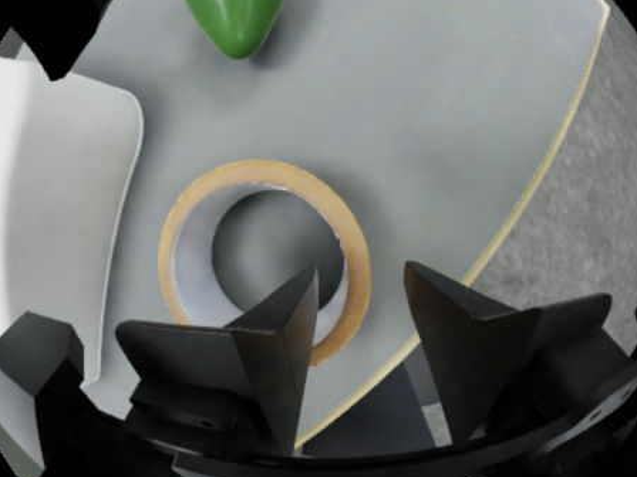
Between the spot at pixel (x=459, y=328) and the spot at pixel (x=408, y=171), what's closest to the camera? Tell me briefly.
The spot at pixel (x=459, y=328).

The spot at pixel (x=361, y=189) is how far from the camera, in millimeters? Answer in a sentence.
It's about 137 mm away.

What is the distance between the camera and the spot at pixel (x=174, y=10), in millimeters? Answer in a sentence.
It's about 127 mm away.

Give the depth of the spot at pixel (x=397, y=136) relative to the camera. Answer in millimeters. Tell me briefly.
Around 132 mm.

